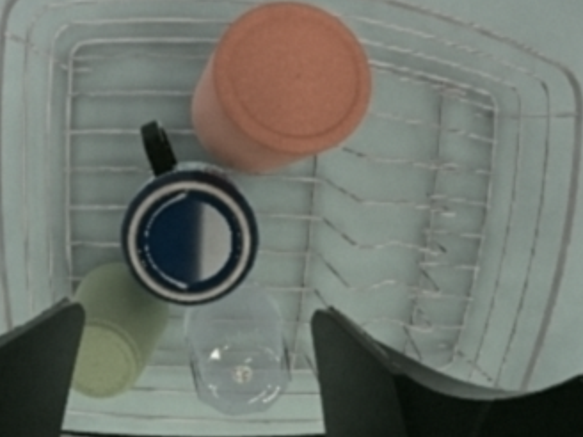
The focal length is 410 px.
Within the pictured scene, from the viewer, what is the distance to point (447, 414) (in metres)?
0.07

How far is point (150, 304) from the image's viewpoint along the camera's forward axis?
0.27 metres

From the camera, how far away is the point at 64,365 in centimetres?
11.2

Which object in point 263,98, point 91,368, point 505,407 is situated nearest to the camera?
point 505,407

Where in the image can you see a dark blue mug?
(173, 219)

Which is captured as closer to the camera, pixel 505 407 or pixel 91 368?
pixel 505 407

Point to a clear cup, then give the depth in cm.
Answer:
(249, 338), 24.2 cm

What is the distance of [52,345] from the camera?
102 millimetres

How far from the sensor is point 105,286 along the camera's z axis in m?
0.26

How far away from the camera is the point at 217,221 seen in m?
0.23

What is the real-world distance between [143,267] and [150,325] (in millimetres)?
56

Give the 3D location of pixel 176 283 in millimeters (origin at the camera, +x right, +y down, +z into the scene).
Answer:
(-67, 37, 230)

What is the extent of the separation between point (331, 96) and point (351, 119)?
12 millimetres

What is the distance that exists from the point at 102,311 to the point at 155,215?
0.07m

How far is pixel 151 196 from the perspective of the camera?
217mm

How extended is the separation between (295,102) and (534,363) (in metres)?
0.29

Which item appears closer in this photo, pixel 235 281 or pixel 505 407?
pixel 505 407

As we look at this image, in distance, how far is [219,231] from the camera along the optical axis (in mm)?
231

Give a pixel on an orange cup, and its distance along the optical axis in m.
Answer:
[263,70], 0.156 m

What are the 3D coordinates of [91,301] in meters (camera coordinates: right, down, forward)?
(-0.128, 0.051, 0.237)
